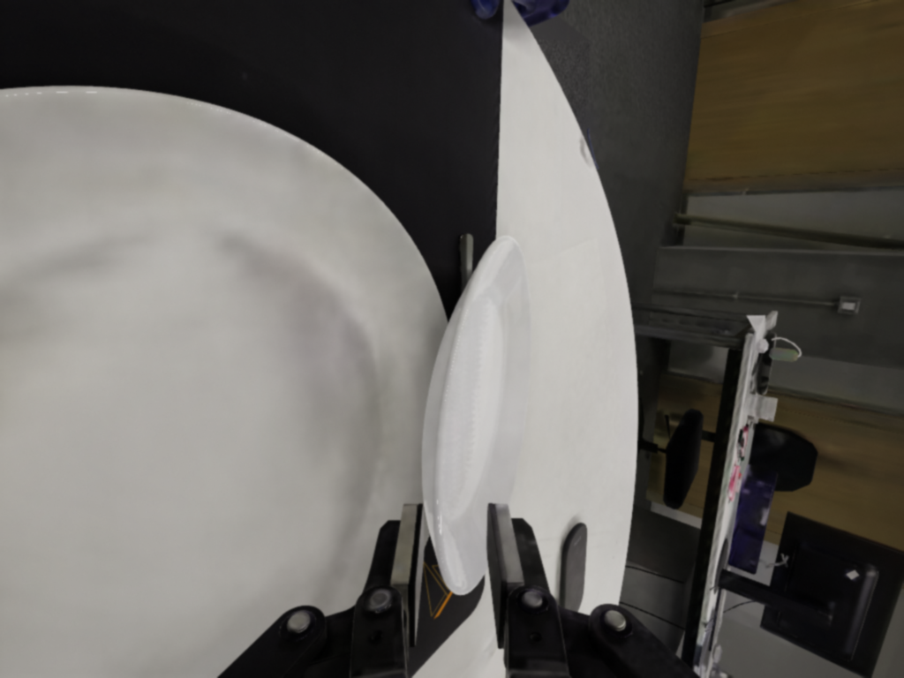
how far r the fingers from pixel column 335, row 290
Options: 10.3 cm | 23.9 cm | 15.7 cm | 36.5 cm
10.3 cm
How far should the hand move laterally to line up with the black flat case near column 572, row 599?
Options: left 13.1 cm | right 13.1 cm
right 13.1 cm
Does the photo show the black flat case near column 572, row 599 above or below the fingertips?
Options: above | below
below
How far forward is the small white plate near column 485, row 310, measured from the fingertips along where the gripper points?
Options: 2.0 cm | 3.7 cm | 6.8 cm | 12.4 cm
12.4 cm
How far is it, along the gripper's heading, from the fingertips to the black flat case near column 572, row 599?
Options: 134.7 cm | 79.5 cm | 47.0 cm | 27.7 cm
27.7 cm
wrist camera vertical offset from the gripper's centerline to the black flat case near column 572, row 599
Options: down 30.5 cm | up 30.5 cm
down 30.5 cm
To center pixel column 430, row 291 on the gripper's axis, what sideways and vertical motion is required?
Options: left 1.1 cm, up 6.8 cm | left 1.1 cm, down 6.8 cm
left 1.1 cm, up 6.8 cm
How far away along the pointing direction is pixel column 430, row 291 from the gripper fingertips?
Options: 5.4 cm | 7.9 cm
7.9 cm
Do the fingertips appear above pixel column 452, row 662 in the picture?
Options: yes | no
yes
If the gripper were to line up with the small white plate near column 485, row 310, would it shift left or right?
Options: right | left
right
